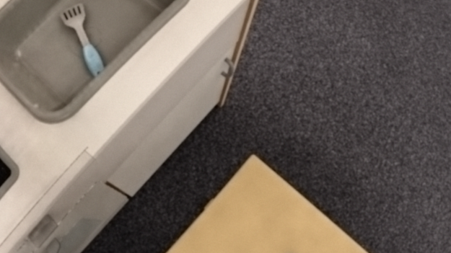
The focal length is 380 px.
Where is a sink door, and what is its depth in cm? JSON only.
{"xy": [149, 161], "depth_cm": 73.6}
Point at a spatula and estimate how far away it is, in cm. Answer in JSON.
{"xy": [95, 59], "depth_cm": 47.5}
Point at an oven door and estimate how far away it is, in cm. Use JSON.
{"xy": [69, 238], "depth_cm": 62.3}
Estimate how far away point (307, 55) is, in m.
1.013
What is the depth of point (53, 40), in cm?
49.3
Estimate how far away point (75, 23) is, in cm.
48.2
